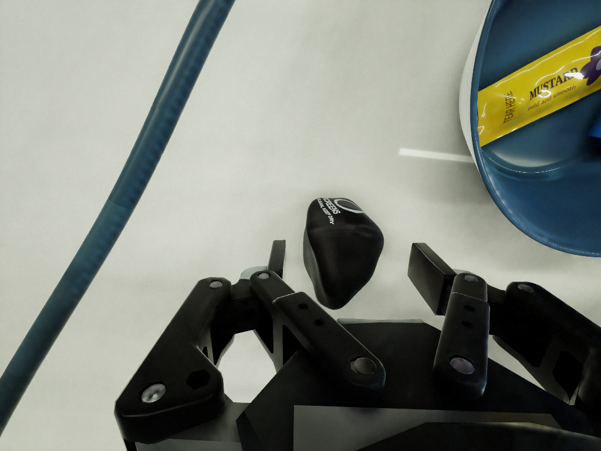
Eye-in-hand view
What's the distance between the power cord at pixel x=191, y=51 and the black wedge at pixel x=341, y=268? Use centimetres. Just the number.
12.4
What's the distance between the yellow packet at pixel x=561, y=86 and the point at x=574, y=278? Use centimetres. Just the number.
15.3
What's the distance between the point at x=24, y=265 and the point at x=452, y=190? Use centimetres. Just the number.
31.8
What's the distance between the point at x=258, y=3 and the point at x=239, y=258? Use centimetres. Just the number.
16.1
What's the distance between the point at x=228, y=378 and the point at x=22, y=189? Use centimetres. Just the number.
21.4
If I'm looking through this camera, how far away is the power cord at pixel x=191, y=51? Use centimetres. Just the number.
9.3
